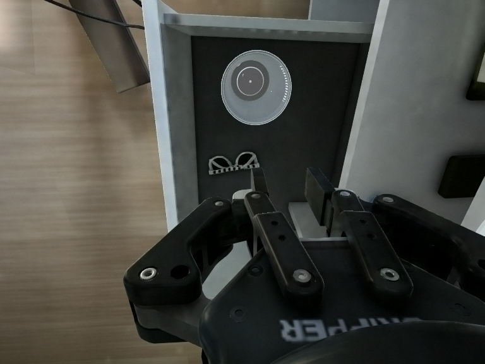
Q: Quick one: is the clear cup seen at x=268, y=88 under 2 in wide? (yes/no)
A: no
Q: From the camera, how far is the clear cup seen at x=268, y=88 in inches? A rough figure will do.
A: It's roughly 21 in from the lens.
